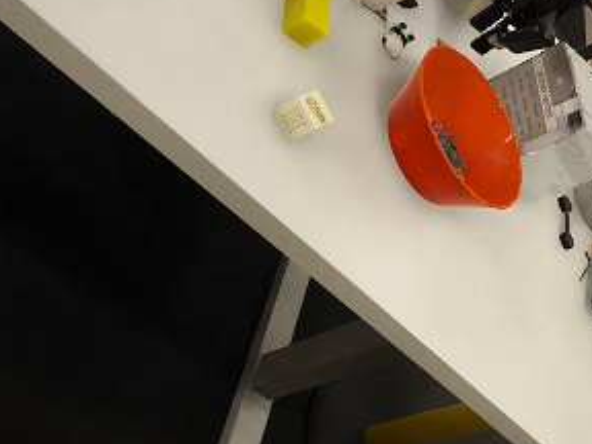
1. Give me the range from the camera to the orange bowl @ (442, 89).
0.80 metres
2. Between the yellow block @ (299, 27) and the surface at (212, 241), which is nearer the lens?
the yellow block @ (299, 27)
3. Estimate the distance between the camera and the surface at (97, 313).
1.38 metres
4. Camera distance of the surface at (122, 432)?
1.34 metres
5. What distance separates the yellow block @ (299, 27) from the orange bowl @ (442, 89)?
0.20 metres
6. Range to the surface at (260, 354)?
1.56 metres
7. The surface at (153, 436) is how far from the surface at (381, 112)?
0.84 metres
